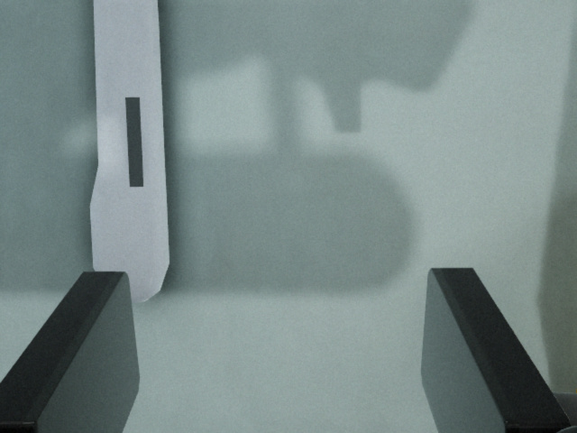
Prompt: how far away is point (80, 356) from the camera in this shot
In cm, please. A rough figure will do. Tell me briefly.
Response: Roughly 8 cm from the viewpoint.

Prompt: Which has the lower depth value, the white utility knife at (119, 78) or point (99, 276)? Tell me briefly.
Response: It's point (99, 276).

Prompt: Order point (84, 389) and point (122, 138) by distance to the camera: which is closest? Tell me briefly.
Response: Looks like point (84, 389).

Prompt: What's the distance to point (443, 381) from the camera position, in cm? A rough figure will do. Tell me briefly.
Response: Depth: 9 cm.

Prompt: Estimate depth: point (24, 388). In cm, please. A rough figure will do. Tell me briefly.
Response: Somewhere near 7 cm.

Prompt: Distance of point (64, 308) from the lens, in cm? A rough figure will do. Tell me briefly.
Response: Its depth is about 8 cm.

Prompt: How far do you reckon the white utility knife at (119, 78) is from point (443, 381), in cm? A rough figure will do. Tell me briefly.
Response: About 11 cm.

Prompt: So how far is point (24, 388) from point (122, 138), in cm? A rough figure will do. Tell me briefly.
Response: 10 cm or so.

